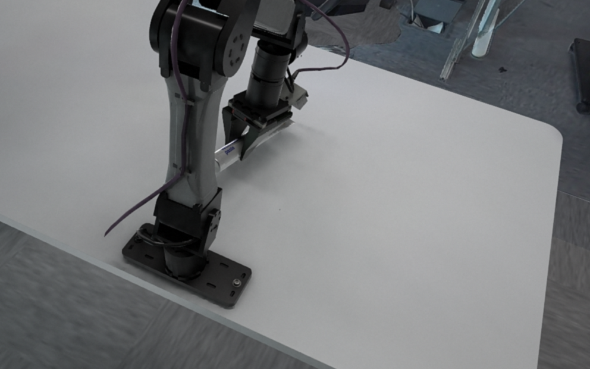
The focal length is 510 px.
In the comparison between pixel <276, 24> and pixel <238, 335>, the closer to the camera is pixel <276, 24>.
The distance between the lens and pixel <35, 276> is 1.60 meters.
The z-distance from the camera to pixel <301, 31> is 0.80 meters.
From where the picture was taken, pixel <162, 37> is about 0.55 meters away.
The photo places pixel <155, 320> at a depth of 1.54 meters.
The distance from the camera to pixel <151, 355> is 1.47 meters.
